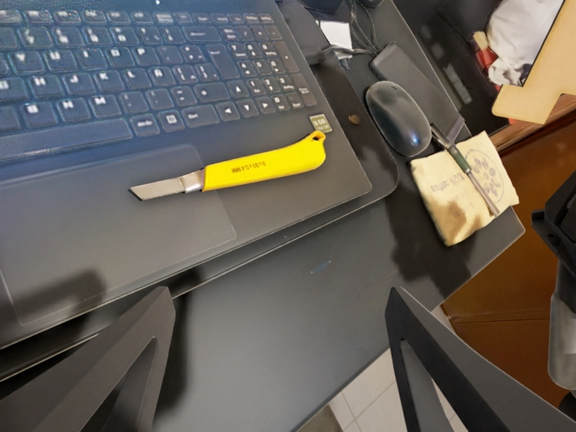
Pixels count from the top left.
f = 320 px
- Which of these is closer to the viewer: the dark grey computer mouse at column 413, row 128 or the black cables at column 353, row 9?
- The dark grey computer mouse is nearer the lens.
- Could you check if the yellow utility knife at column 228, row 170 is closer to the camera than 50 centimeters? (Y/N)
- Y
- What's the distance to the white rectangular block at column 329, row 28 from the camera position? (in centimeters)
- 37.2 centimeters or so.
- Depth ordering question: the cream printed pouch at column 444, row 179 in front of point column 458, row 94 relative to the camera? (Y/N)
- Y
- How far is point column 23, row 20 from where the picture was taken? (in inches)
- 8.2 inches.
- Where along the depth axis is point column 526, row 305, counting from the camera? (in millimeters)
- 1114 millimeters.
